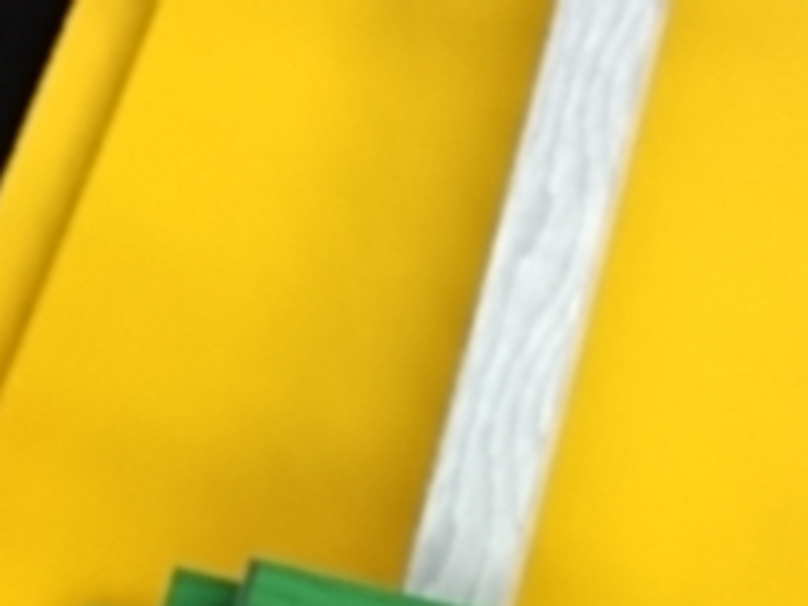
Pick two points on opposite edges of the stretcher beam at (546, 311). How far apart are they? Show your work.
Actual size ~ 2.0 cm
Edges: (480, 295), (585, 322)
Size in the image = sqrt((585 - 480)**2 + (322 - 295)**2) = 108 px
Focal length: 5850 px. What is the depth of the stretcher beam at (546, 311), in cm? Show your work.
Distance = focal length * actual size / size in the image = 5850 * 2.0 / 108 = 108.3 cm
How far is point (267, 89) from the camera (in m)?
1.123
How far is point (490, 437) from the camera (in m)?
1.043
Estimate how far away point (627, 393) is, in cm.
110.3
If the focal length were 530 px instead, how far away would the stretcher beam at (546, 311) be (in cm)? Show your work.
Distance = focal length * actual size / size in the image = 530 * 2.0 / 108 = 9.8 cm
